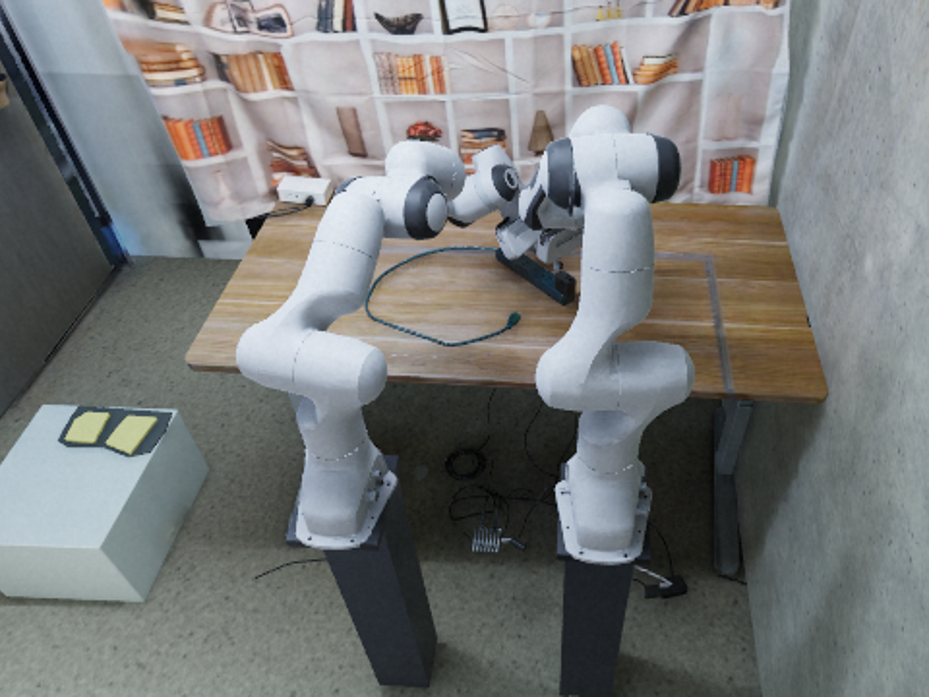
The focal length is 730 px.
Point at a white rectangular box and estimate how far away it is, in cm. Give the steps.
Location: (122, 506)
Edges: (12, 447), (166, 555)
Span in pixels = √((166 - 12)² + (555 - 447)²) = 188 px
True span ≈ 55.5 cm
Distance from the camera = focal length × true span / span in pixels = 730 × 55.5 / 188 = 215.5 cm
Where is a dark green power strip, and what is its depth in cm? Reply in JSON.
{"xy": [531, 272], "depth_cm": 187.6}
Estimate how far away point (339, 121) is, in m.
2.017
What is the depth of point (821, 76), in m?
1.817
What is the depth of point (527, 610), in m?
2.179
